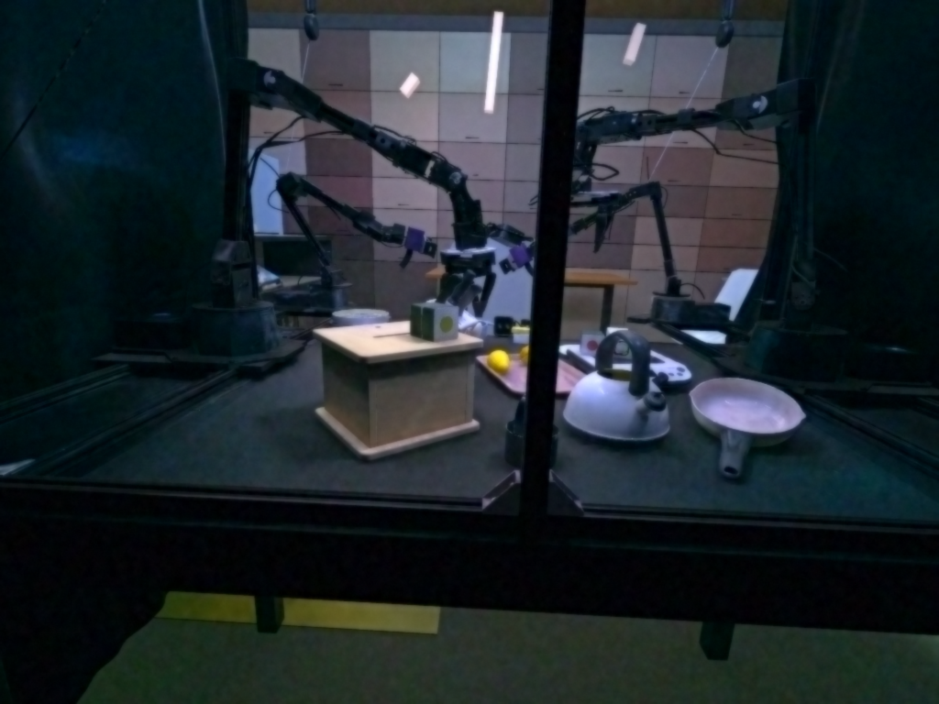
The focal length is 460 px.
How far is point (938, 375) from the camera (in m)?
0.702
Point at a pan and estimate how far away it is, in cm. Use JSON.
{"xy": [746, 405], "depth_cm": 59.6}
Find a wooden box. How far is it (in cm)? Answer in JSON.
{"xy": [416, 390], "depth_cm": 49.1}
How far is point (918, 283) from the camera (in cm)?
73.7
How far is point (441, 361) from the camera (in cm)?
50.2
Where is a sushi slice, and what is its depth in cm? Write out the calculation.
Position in the image: (434, 323)
Endpoints: (422, 323), (458, 323)
Size in the image = 458 − 422 = 36 px
Actual size ≈ 4.0 cm
Depth = focal length × actual size ÷ size in the image = 460 × 4.0 ÷ 36 = 51.1 cm
